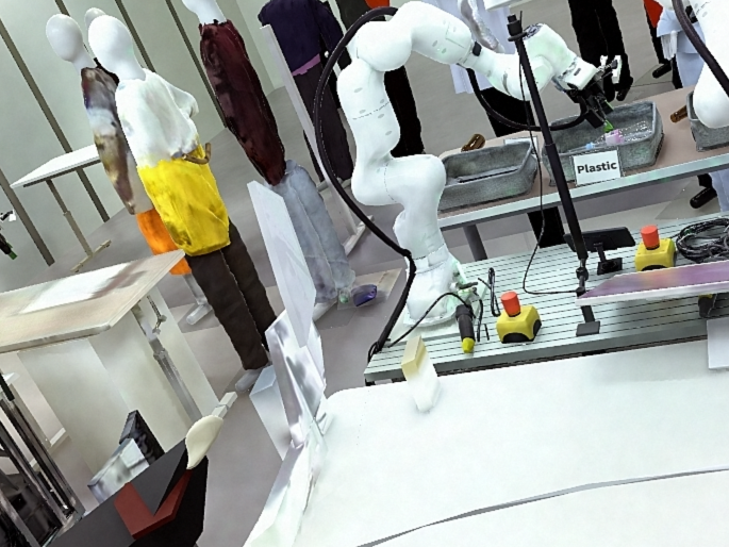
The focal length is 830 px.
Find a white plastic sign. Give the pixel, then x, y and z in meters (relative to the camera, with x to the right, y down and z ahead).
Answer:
(591, 163), at (0.577, -0.281, 2.122)

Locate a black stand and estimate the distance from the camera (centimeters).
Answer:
(602,245), 196.6 centimeters

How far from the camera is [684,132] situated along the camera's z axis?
2202 millimetres

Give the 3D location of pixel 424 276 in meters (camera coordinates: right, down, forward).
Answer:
(0.149, 0.007, 2.072)

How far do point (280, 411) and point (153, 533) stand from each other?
52.9cm

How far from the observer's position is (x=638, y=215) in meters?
3.862

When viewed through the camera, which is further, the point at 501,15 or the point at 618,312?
the point at 501,15

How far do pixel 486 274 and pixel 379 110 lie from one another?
57.5 centimetres

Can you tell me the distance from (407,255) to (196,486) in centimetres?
78.2

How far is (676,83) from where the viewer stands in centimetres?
351.2

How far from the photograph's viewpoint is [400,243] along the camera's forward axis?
6.855ft

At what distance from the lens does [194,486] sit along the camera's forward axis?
6.740 feet

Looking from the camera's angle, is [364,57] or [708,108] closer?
[708,108]

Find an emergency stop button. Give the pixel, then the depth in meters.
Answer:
(518,321), 1.842 meters

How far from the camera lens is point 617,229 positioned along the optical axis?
1.917 metres

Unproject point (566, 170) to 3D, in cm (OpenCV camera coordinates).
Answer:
(52.7, -26.8, 217.0)

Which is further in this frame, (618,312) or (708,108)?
(618,312)

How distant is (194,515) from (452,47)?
4.240 feet

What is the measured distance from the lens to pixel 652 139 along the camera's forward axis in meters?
2.070

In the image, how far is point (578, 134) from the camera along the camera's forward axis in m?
2.336
